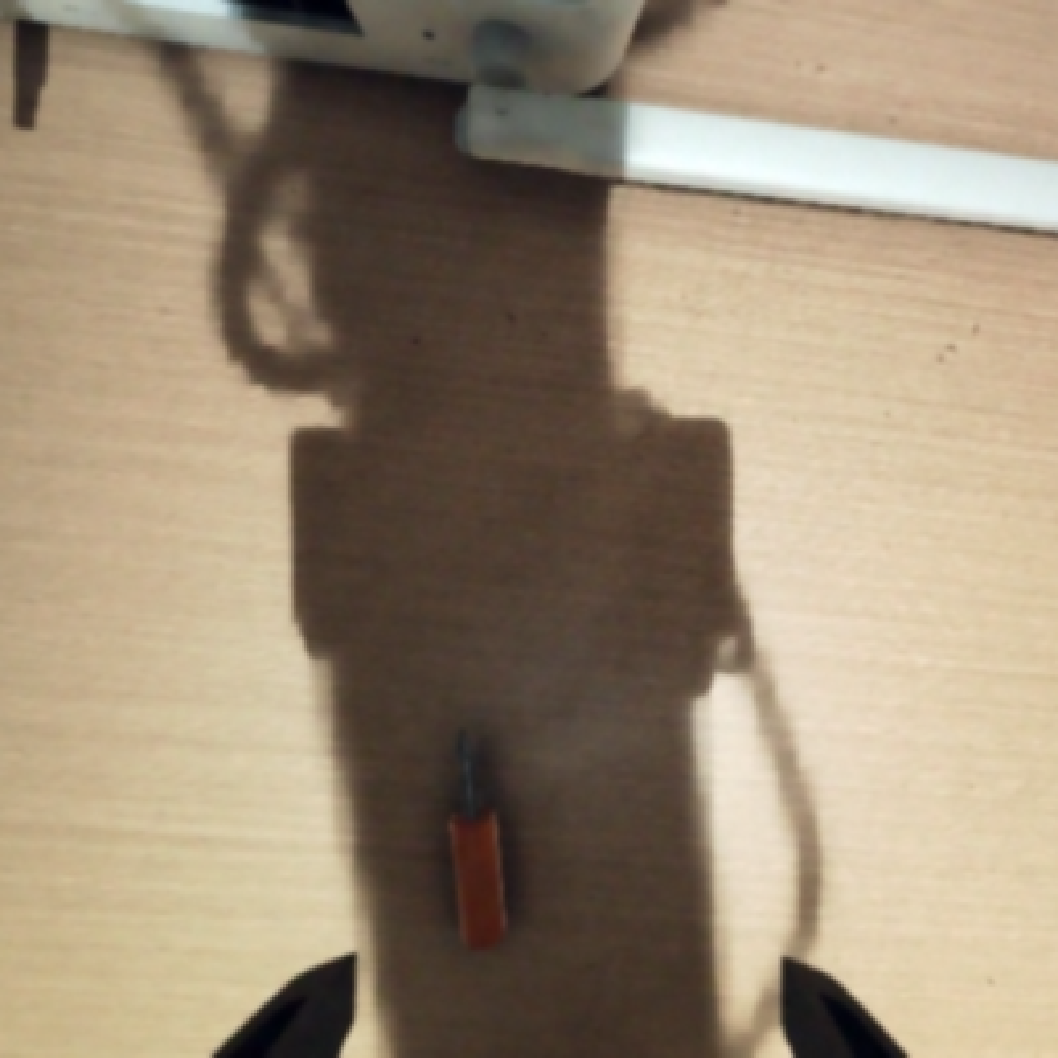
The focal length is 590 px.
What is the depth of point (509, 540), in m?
0.159
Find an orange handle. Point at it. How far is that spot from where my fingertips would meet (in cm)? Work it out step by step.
Where the fingertips would meet: pixel (567, 991), depth ≈ 9.4 cm
Orange handle: pixel (480, 871), depth ≈ 15.2 cm
Forward = object depth − fingertip depth = 15.2 − 9.4 = 5.8 cm
Right of the fingertips ≈ -2.6 cm
Down from the fingertips ≈ 1.5 cm
Straight-line distance = √(forward² + right² + down²) = √(5.8² + (-2.6)² + 1.5²) = 6.5 cm
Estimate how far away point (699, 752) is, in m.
0.166
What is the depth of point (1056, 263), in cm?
16.3
